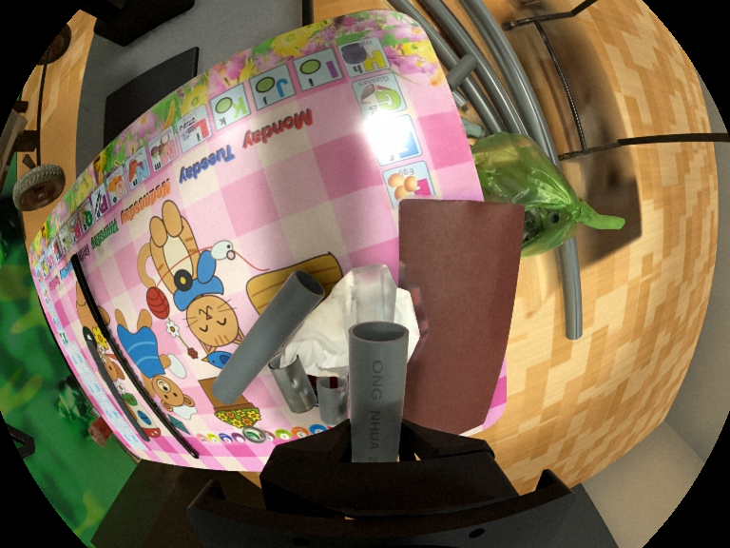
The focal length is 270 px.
Order the point at [273, 246] and the long grey pipe at [528, 105] by distance to the camera: which is closest? Reply in plain English.
Answer:
I'd say the point at [273, 246].
Order the point at [375, 146] and the point at [325, 381] by distance to the camera: which is closest? Reply in plain English.
Answer:
I'd say the point at [375, 146].
Order the point at [499, 229] and the point at [504, 362] by distance to the camera: which is closest? Reply in plain English.
Answer:
I'd say the point at [499, 229].
Order the point at [316, 52] and the point at [146, 108] by distance to the camera: which is closest? Reply in plain English.
Answer:
I'd say the point at [316, 52].
Not the pixel distance, the real one: how far is the long grey pipe at [528, 105] from the point at [375, 146]? Reply in plain English.
Answer:
I get 434 millimeters.
For the log: distance between the point at [504, 362] and the point at [316, 52]? Reply in plain English.
Answer:
They're about 300 millimeters apart.
